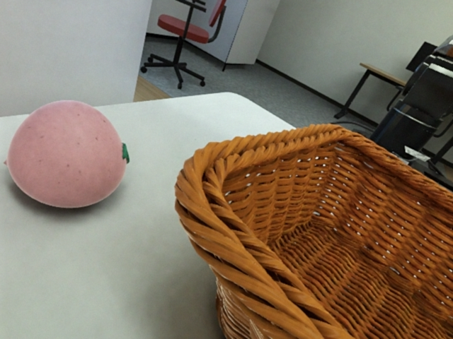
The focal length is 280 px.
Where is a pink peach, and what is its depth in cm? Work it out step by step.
Pixel: (57, 135)
Edge pixels: (29, 195), (106, 118)
Size in the image = sqrt((106 - 29)^2 + (195 - 118)^2) = 109 px
Real size ≈ 6.1 cm
Depth = focal length * real size / size in the image = 280 * 6.1 / 109 = 15.7 cm
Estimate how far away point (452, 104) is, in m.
0.416
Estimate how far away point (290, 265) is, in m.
0.179
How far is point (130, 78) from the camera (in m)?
0.345
